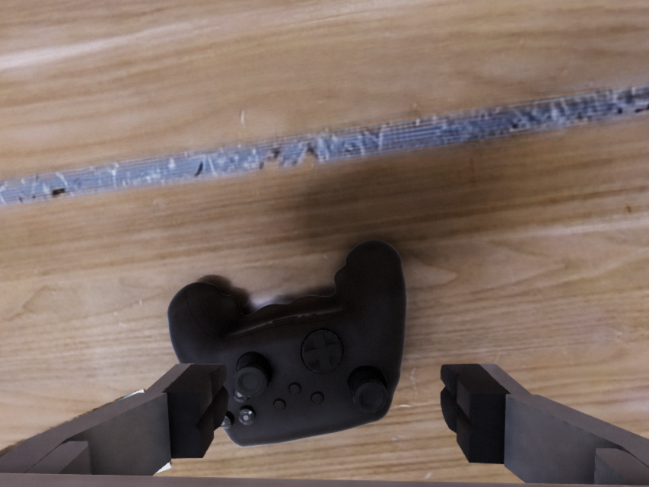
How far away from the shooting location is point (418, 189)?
190mm

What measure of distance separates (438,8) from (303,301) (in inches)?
8.64

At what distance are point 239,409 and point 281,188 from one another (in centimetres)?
14.4

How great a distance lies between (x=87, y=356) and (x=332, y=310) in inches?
7.87

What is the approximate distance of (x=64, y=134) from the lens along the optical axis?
201 millimetres

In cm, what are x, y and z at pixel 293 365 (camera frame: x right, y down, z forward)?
(-1.8, 6.8, 14.9)

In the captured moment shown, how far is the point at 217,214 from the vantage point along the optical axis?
0.647 feet

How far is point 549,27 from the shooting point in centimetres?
18.2

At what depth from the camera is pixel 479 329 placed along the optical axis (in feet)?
0.628

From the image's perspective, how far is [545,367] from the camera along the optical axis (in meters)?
0.190

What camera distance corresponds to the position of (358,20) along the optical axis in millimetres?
188

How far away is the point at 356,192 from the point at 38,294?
0.849 feet

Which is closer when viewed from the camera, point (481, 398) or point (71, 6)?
point (481, 398)

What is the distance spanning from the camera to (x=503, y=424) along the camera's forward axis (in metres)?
0.065

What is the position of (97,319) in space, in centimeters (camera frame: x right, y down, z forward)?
(-17.6, 5.9, 20.5)
